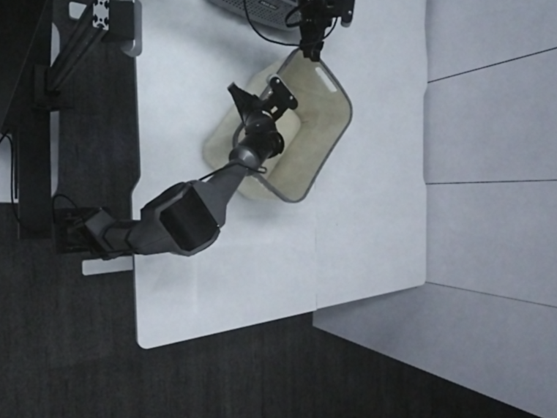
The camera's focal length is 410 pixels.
Prompt: Compared with the surface at (x=466, y=0), is the surface at (x=137, y=126) closer to the camera?
Response: Yes

Prompt: Please compare the surface at (x=283, y=135) and the surface at (x=340, y=13) and say which is nearer to the camera. Reply in plain English.
Response: Going with the surface at (x=340, y=13).

Prompt: Report the depth value at the surface at (x=312, y=2). Report lengths in mm. Reply in plain English.
Response: Estimated at 846 mm.

Prompt: Depth reading at the surface at (x=435, y=111)? Report lengths in mm. Reply in plain English.
Response: Close to 1652 mm.

Prompt: How far does the camera sit from the surface at (x=257, y=20)? Report lengths in mm. Reply in plain English.
Response: Approximately 1165 mm.

